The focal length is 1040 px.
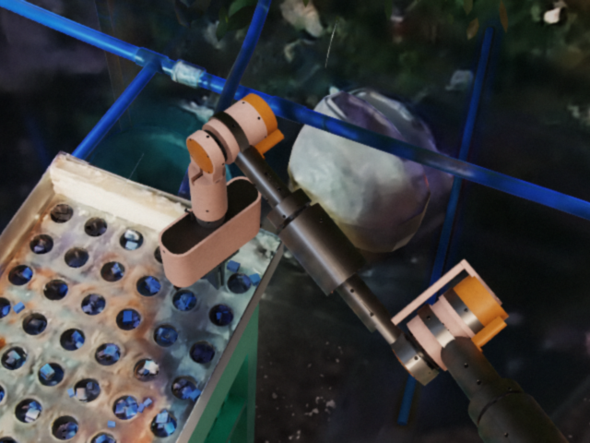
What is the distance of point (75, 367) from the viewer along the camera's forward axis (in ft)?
4.548

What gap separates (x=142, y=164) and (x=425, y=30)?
35.50 inches

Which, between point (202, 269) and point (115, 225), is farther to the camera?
point (115, 225)

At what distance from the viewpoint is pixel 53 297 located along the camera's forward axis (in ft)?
4.757

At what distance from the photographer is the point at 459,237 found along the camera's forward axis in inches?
97.99

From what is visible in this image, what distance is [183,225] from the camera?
127.4cm

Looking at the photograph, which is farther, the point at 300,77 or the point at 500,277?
the point at 300,77

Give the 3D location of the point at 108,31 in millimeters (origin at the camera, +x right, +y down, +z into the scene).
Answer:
(-410, -416, 2274)

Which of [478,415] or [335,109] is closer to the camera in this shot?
[478,415]

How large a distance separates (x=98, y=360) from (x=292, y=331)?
0.968 meters

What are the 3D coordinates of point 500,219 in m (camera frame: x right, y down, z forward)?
(0.499, -0.006, 2.521)

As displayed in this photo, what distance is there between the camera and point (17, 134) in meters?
2.583

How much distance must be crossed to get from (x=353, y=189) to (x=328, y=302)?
28.3cm

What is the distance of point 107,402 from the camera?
1.361 metres

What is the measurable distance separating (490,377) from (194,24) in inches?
75.64

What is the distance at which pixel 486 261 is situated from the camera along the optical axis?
8.066 feet

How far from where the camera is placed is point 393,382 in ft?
7.516

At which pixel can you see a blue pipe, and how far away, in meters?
[560, 199], 1.641 meters
